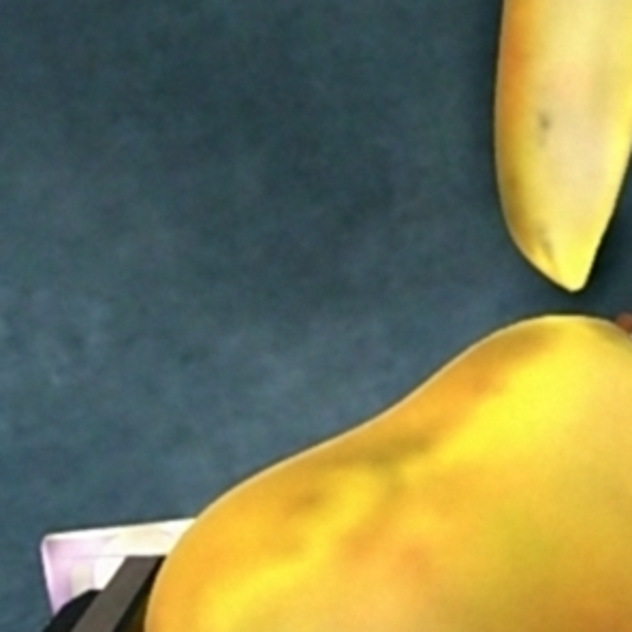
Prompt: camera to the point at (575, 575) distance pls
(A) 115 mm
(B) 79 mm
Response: (A)

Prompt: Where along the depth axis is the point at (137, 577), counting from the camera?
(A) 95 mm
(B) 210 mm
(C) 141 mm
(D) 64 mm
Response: (C)

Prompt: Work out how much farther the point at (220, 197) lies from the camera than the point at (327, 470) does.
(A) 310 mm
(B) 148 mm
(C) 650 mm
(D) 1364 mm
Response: (B)

